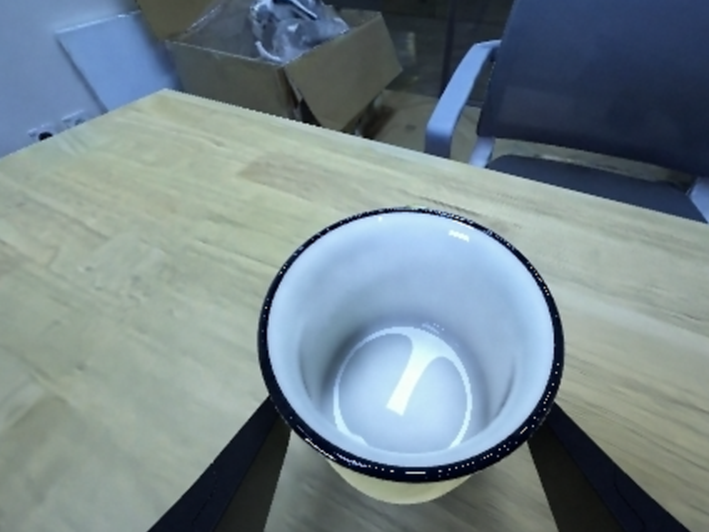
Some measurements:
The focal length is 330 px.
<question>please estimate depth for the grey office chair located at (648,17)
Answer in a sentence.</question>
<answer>It's 46.5 cm away.</answer>
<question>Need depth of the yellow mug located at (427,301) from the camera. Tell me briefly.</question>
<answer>About 17.5 cm from the camera.</answer>
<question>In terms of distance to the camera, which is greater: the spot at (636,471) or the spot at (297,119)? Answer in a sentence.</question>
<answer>The spot at (297,119) is the more distant one.</answer>
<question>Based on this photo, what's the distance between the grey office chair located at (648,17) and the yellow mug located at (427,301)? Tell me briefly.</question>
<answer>Estimated: 69.8 cm.</answer>
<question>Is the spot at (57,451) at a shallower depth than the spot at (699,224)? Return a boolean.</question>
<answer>True</answer>
